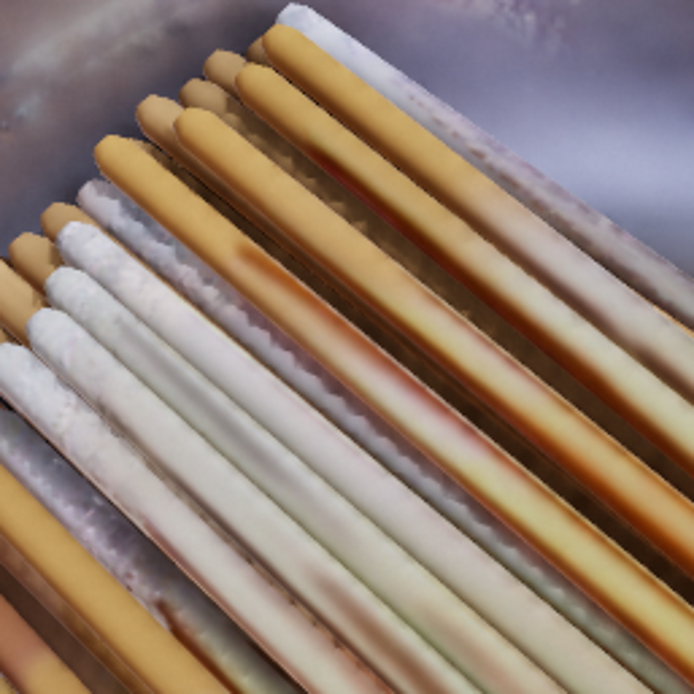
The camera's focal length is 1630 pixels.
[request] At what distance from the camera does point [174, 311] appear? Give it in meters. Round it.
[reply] about 0.20m
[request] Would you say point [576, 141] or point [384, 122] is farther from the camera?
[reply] point [576, 141]
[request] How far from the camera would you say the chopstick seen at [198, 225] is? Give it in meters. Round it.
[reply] about 0.21m
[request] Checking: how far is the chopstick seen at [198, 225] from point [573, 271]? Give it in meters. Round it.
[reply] about 0.05m
